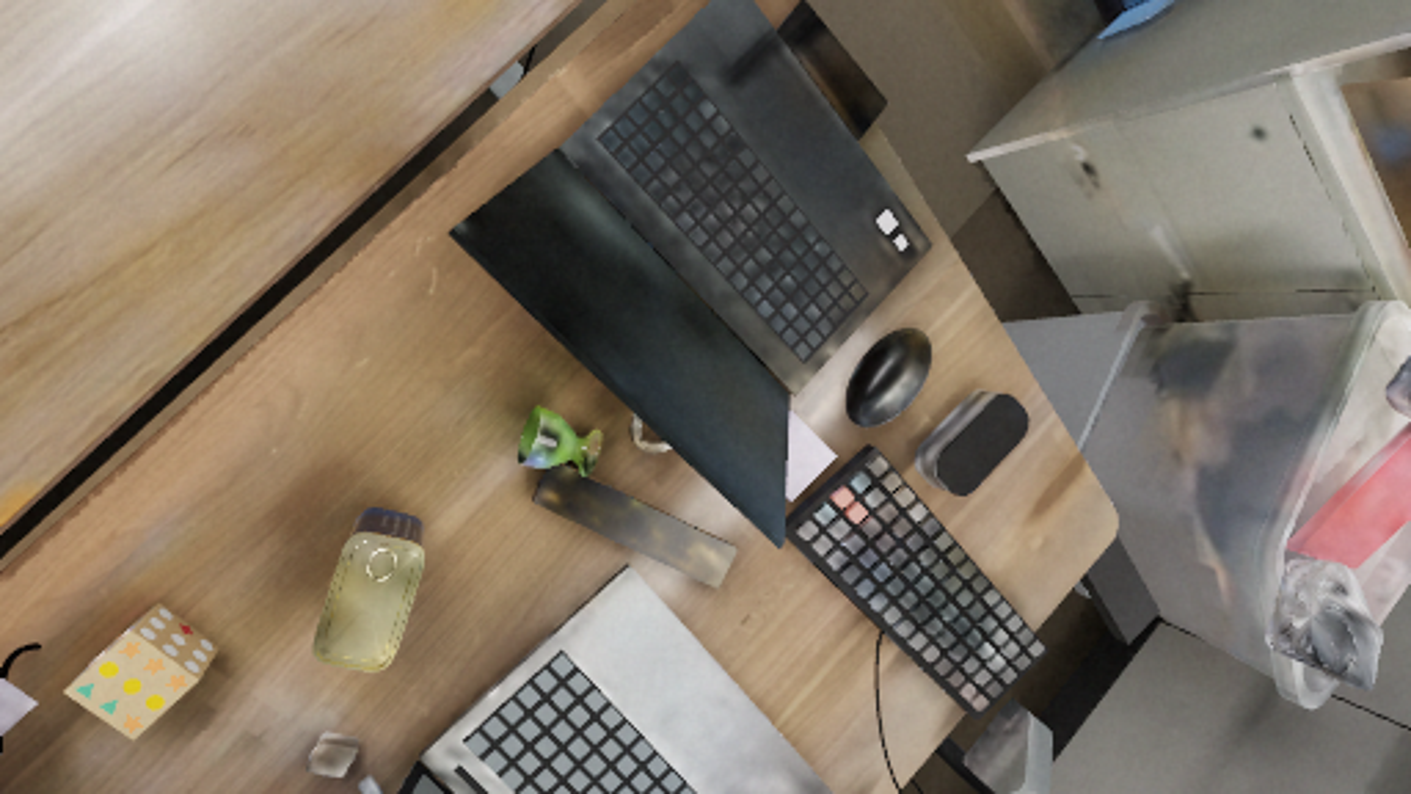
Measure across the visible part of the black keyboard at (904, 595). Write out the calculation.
True span ≈ 11.9 cm
Edges: (875, 625), (957, 543)
Apparent span = √((957 - 875)² + (625 - 543)²) = 116 px
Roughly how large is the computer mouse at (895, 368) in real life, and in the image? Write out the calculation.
True span ≈ 11.0 cm
Edges: (848, 416), (928, 336)
Apparent span = √((928 - 848)² + (416 - 336)²) = 113 px
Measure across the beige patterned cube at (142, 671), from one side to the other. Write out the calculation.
True span ≈ 5.8 cm
Edges: (112, 642), (173, 702)
Apparent span = √((173 - 112)² + (702 - 642)²) = 86 px
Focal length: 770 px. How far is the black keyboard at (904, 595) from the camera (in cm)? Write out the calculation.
Distance = focal length × true span / apparent span = 770 × 11.9 / 116 = 79.0 cm
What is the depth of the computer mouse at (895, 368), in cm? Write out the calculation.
Distance = focal length × true span / apparent span = 770 × 11.0 / 113 = 75.0 cm
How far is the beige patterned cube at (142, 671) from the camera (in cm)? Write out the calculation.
Distance = focal length × true span / apparent span = 770 × 5.8 / 86 = 51.9 cm
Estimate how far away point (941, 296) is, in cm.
77.8
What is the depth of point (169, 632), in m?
0.56
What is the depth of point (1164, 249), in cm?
151.7
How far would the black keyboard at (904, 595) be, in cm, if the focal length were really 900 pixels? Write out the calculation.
Distance = focal length × true span / apparent span = 900 × 11.9 / 116 = 92.3 cm
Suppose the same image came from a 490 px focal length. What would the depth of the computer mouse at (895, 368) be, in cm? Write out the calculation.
Distance = focal length × true span / apparent span = 490 × 11.0 / 113 = 47.7 cm
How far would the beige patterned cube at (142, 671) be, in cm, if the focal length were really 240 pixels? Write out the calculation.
Distance = focal length × true span / apparent span = 240 × 5.8 / 86 = 16.2 cm
